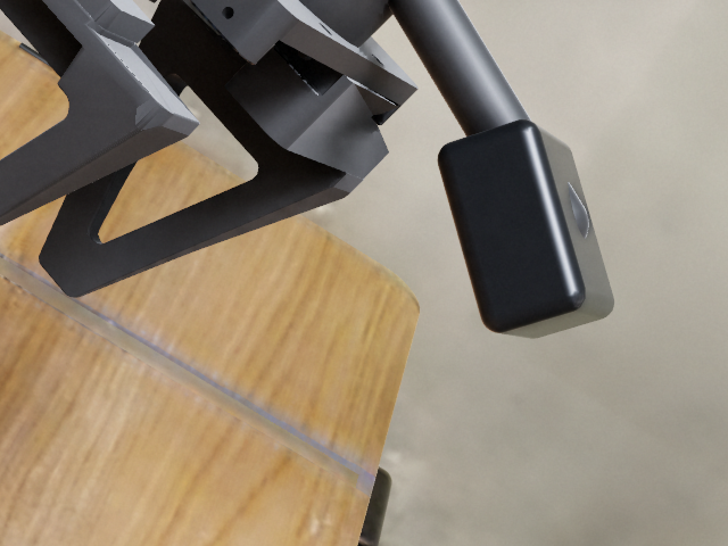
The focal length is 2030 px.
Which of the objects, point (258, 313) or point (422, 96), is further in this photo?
point (422, 96)

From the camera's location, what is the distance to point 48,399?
884 mm

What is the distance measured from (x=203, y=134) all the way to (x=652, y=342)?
0.28 m

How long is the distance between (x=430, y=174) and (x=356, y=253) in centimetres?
6.4

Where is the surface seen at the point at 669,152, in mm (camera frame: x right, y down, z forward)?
(170, -67, 1124)

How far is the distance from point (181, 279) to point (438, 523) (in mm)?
289

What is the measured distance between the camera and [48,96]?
1.11 meters

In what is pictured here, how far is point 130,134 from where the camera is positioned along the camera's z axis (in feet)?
1.30

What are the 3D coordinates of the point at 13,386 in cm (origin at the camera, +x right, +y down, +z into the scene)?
(-15.2, 4.9, 87.8)

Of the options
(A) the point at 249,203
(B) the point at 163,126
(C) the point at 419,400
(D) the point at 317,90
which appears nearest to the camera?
(B) the point at 163,126

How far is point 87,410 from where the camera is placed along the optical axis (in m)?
0.89

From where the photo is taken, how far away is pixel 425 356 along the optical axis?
119.3cm

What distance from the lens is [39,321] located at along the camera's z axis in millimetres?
930

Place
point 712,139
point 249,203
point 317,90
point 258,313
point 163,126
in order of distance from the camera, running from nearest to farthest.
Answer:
1. point 163,126
2. point 317,90
3. point 249,203
4. point 258,313
5. point 712,139

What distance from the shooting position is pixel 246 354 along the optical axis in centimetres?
100.8

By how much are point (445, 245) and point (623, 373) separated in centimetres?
13.0

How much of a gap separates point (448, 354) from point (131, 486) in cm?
35.9

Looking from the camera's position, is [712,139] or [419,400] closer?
[712,139]

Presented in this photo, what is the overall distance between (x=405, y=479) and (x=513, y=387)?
0.09m

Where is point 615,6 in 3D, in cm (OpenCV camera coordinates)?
(13.6, -14.4, 109.5)

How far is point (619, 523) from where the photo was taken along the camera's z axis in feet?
4.00

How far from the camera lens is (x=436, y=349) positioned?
119.0cm

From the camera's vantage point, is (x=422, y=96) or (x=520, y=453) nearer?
(x=422, y=96)
